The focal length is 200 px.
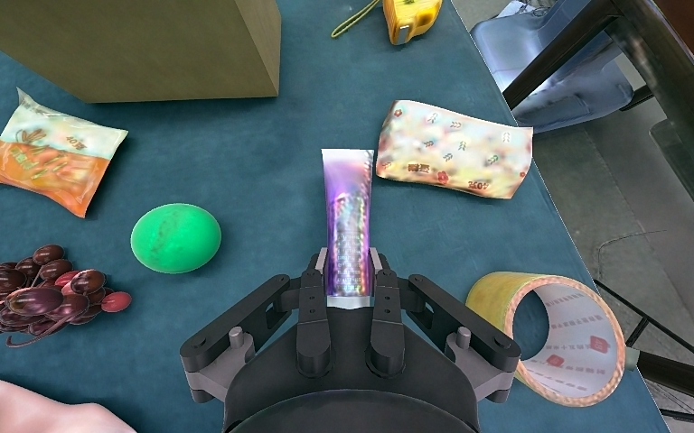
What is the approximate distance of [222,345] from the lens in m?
0.084

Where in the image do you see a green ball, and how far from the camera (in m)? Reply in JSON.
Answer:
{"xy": [154, 238], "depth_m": 0.156}

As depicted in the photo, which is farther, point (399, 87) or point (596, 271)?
point (596, 271)

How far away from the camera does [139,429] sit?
0.184m

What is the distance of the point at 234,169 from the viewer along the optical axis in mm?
235

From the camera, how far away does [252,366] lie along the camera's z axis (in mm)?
73

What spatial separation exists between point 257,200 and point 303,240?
6.9 cm

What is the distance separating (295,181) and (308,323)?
0.177 meters

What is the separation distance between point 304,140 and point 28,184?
0.280 m

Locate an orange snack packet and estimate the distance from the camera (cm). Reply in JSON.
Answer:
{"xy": [82, 157], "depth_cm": 21.6}

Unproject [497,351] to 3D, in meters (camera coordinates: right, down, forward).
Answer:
(0.057, 0.051, 0.077)

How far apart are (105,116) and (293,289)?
1.094 ft

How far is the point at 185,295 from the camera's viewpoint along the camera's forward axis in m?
0.207

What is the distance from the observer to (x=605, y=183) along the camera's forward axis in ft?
3.392

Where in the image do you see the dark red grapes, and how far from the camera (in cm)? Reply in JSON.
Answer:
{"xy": [40, 313], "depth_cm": 14.0}

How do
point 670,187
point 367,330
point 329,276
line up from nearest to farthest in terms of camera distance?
point 367,330 → point 329,276 → point 670,187

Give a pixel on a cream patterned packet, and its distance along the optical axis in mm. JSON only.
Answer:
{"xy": [462, 165], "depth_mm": 205}

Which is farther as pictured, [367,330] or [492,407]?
[492,407]

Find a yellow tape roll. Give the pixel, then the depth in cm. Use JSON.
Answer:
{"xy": [574, 343], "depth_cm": 17.9}

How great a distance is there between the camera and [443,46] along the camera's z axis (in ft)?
0.893

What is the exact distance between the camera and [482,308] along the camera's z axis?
0.593 ft

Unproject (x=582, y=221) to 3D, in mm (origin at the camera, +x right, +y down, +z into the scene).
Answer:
(1146, 24, 993)
